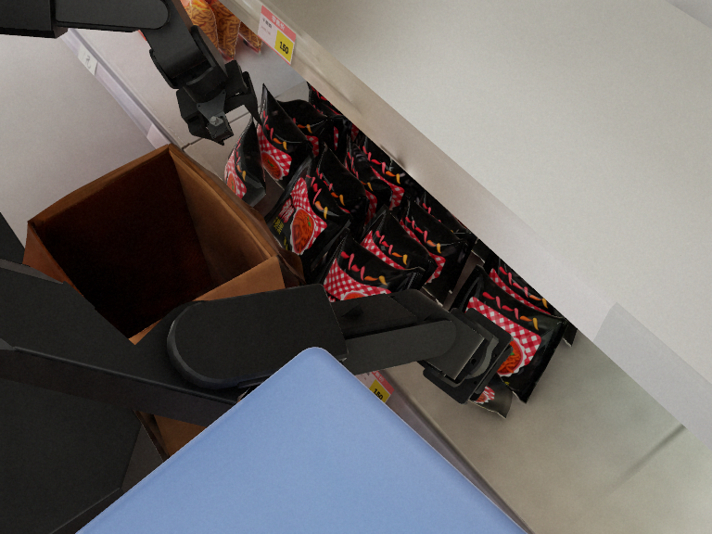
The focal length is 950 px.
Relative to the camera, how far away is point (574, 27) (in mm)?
978

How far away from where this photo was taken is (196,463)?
654mm

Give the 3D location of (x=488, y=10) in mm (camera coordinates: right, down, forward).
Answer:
(141, -273, 1006)

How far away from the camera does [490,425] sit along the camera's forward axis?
126.9 cm

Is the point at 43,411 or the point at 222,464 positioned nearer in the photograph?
the point at 222,464

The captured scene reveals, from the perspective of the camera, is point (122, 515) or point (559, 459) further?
point (559, 459)

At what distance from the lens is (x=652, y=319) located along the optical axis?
2.487 ft

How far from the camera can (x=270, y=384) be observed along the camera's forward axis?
2.261 feet

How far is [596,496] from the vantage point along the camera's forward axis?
1.20m

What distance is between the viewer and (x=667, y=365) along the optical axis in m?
0.74

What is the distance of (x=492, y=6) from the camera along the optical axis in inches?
39.75

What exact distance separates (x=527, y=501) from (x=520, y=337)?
21.1cm

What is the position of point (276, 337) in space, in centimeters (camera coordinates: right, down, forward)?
(-7.3, 6.5, 86.6)

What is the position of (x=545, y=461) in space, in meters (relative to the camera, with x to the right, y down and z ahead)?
(0.247, 0.253, 1.231)

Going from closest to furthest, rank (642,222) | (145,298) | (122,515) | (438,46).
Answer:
(122,515)
(642,222)
(438,46)
(145,298)

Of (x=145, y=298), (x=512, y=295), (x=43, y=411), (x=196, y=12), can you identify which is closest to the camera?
(x=43, y=411)

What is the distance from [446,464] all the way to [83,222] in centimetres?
85.8

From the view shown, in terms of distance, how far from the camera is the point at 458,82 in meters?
0.94

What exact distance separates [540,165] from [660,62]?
0.18 meters

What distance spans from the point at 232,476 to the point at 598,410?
2.451 feet

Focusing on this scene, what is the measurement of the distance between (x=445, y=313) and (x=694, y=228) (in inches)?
11.13

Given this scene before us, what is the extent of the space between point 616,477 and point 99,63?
1.21 meters

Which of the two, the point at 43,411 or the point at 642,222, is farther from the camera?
the point at 43,411
